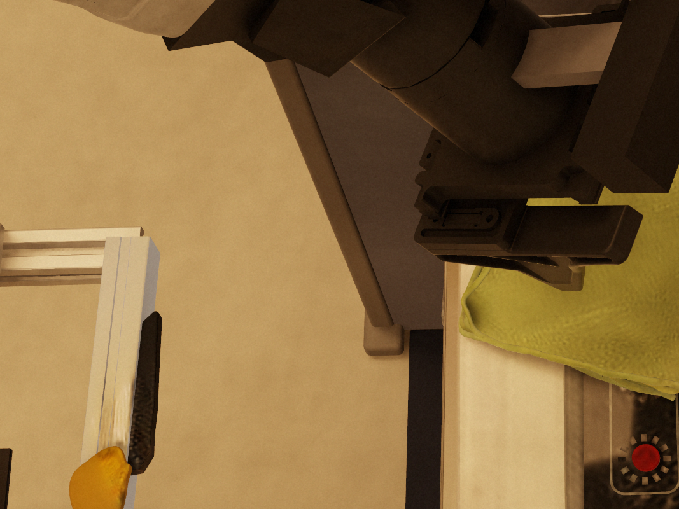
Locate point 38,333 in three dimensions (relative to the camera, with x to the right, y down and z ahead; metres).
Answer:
(-0.238, 0.063, 1.762)

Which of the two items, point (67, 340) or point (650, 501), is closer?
point (650, 501)

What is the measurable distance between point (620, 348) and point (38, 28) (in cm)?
102.2

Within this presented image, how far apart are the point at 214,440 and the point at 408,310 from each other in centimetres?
18.2

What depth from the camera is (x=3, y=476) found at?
927 mm

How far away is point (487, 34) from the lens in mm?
796

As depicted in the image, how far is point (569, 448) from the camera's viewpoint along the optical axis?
94.4 cm

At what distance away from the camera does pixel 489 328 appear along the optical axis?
0.967m

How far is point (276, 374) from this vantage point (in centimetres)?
171.6

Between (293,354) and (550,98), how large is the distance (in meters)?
0.921

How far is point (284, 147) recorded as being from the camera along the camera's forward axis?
5.875ft

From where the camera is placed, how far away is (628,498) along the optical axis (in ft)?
3.056

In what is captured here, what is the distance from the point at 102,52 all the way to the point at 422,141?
52.8 cm

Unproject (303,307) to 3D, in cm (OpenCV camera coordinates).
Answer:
(-2.8, 4.1, 173.4)

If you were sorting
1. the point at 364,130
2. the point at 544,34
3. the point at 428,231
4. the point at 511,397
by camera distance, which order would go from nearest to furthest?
the point at 544,34 → the point at 428,231 → the point at 511,397 → the point at 364,130

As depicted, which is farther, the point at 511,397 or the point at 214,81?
the point at 214,81

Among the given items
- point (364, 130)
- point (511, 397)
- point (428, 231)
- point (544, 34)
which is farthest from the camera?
point (364, 130)

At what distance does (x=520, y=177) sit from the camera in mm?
822

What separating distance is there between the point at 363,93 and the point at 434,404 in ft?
1.338

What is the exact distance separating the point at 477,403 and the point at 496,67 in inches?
8.26

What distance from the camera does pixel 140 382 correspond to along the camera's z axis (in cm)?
93.9

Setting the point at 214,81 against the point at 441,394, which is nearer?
the point at 441,394

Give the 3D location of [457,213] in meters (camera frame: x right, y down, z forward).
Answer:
(0.046, -0.016, 0.867)
